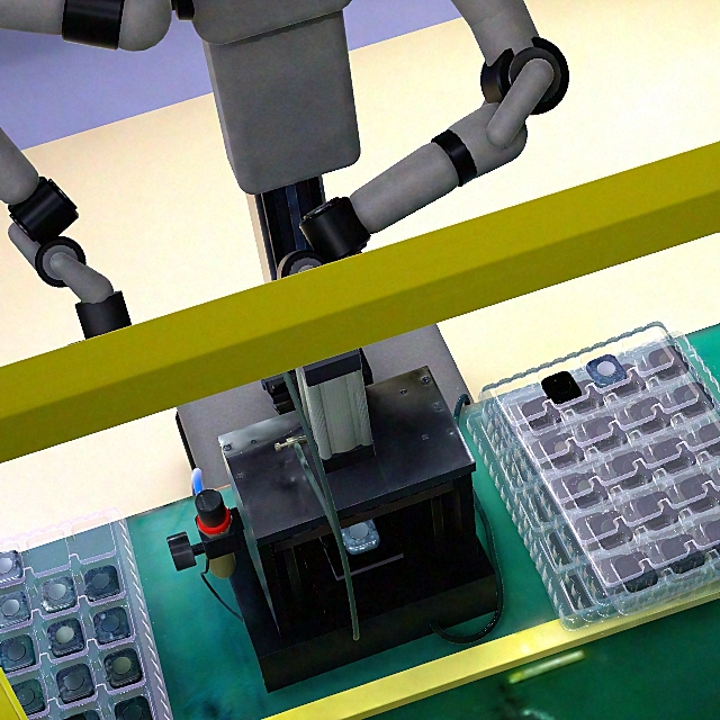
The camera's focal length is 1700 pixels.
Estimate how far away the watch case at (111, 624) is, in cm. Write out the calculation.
Actual span: about 3.8 cm
Opposite edges: (95, 629), (128, 620)
Span in the image = sqrt((128 - 95)^2 + (629 - 620)^2) = 34 px
Depth = focal length * actual span / span in the image = 1700 * 3.8 / 34 = 190.0 cm
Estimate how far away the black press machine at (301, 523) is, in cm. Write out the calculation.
Actual span: about 33.5 cm
Opposite edges: (176, 569), (474, 460)
Span in the image = sqrt((474 - 176)^2 + (569 - 460)^2) = 317 px
Depth = focal length * actual span / span in the image = 1700 * 33.5 / 317 = 179.7 cm
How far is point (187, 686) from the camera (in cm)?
192.3
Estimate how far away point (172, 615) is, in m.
1.983
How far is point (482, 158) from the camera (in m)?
1.905
